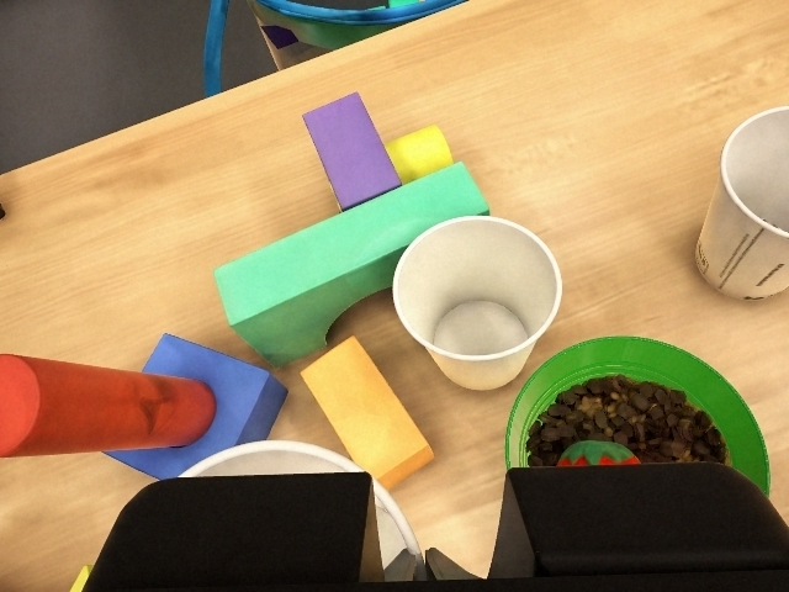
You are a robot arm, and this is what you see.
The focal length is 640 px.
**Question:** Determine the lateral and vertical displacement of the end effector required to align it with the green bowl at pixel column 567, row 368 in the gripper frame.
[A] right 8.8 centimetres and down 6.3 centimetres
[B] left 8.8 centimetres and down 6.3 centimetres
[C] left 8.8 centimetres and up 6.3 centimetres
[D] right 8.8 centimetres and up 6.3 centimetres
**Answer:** [A]

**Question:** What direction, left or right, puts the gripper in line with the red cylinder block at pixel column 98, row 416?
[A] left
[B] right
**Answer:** [A]

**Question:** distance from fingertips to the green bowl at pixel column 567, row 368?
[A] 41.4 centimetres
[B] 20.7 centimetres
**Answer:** [B]

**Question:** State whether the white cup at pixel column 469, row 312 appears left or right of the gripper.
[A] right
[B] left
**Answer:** [A]

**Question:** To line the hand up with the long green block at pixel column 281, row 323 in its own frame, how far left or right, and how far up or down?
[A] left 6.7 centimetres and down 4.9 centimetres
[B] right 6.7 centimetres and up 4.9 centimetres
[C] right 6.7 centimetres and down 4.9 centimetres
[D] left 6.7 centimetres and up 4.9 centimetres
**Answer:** [A]

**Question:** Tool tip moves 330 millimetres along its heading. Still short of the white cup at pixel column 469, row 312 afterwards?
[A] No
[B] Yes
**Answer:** [A]

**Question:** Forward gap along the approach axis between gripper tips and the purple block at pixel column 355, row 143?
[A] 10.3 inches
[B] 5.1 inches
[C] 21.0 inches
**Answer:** [A]

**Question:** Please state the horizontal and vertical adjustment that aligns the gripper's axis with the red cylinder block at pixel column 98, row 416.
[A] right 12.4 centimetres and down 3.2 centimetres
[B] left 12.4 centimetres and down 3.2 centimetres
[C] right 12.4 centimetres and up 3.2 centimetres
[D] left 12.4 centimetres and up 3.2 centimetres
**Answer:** [B]

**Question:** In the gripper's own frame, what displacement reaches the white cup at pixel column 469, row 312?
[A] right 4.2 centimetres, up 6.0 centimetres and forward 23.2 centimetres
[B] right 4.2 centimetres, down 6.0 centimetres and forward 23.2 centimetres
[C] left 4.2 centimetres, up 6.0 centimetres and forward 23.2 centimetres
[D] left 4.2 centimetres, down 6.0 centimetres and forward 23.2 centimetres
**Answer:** [B]

